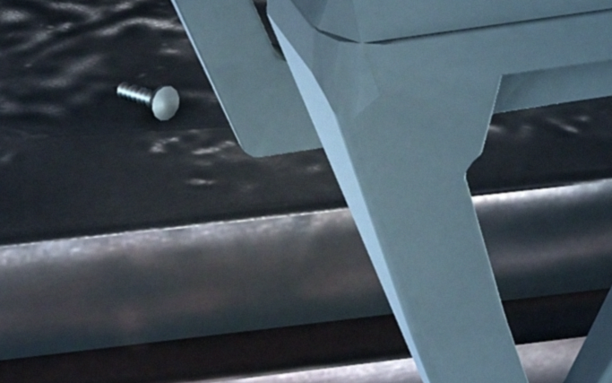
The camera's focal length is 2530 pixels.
Prompt: What depth would a depth sensor at the camera report for the screw at [157, 101], in m?
Response: 0.469 m.

Prompt: From the viewpoint of this shot, is the point at [275, 152] under 0.6 m away?
Response: Yes.

Prompt: Roughly how much farther back than the point at [517, 1] is the point at [262, 100], in m?
Response: 0.128 m.

Prompt: At what distance from the camera does the point at [391, 136] appear, in m?
Response: 0.239 m.

Prompt: Work out how far the point at [517, 1] is from the screw at [157, 101]. I need it in m.
Response: 0.239 m.

Prompt: Distance of the point at [513, 31] from camera < 0.12 m?
Response: No.

